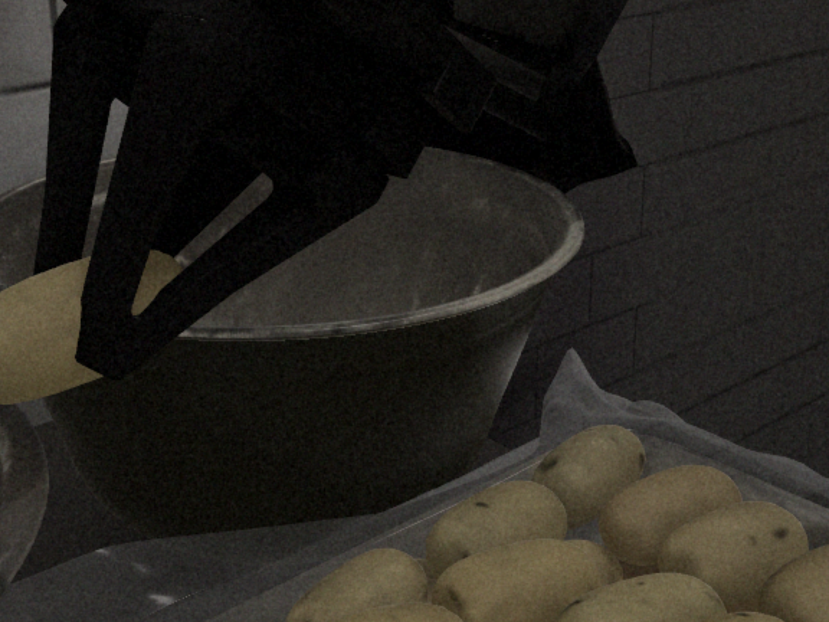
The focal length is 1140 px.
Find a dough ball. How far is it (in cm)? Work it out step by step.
Pixel: (17, 327)
Opposite edges: (11, 285), (48, 395)
Apparent size = √((48 − 11)² + (395 − 285)²) = 116 px
Actual size ≈ 2.6 cm
Distance from the camera = focal length × actual size ÷ apparent size = 1140 × 2.6 ÷ 116 = 25.6 cm
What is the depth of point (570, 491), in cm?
41.4
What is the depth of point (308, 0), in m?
0.260
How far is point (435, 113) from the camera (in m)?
0.272
